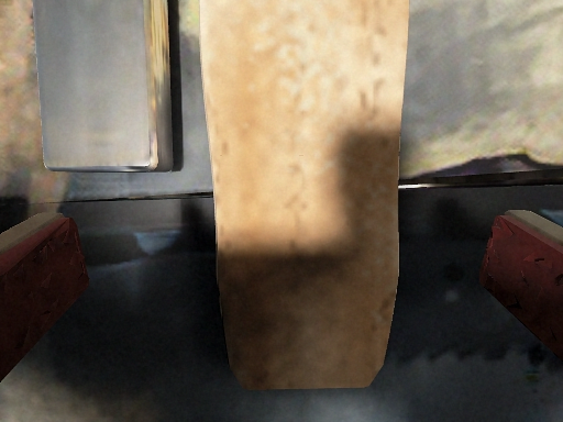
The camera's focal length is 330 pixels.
**Question:** Along the viewing direction, how far away is the spot at pixel (x=542, y=379)?
Options: 0.428 metres | 0.242 metres | 0.078 metres | 0.137 metres
**Answer:** 0.137 metres

**Question:** I want to know how far the light brown wood slat located at (x=305, y=263) is from the camera.
Options: 0.171 metres | 0.268 metres | 0.108 metres | 0.422 metres
**Answer:** 0.108 metres

**Question:** For this image, is the spot at pixel (x=267, y=160) less than 0.05 metres away from the camera?
Options: Yes | No
**Answer:** No

**Question:** Find the depth of the spot at pixel (x=385, y=408).
Options: 0.297 metres | 0.137 metres | 0.643 metres
**Answer:** 0.137 metres

